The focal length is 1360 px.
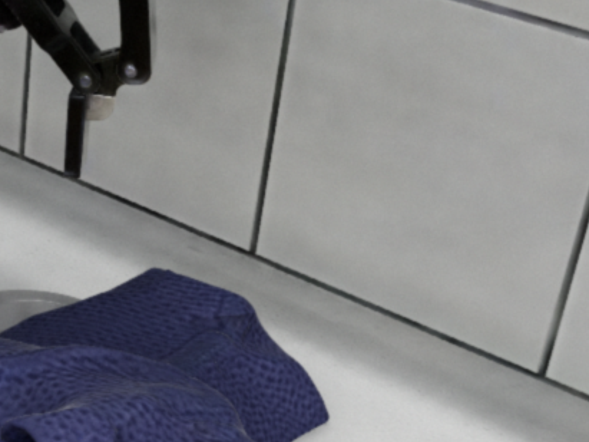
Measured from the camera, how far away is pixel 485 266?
80.4 cm

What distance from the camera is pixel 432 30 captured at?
0.777m

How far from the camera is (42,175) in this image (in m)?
0.958

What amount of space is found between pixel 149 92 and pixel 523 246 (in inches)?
10.57

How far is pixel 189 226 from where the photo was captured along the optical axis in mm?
911

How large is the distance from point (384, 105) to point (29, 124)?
286 mm

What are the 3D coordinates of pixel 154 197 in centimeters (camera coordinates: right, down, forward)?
(-9.5, -1.6, 92.0)

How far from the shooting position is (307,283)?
873 mm

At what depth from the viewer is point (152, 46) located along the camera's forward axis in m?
0.552

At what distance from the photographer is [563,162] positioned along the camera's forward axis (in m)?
0.760

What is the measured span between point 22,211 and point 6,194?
2.8cm

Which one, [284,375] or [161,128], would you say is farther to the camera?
[161,128]

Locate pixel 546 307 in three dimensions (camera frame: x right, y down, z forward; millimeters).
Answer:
(143, 50, 791)

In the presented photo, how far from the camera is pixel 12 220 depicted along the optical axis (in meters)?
0.888

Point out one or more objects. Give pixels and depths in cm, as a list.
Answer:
- blue cloth (185, 389): 62.0 cm

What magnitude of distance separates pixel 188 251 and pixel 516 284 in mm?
217
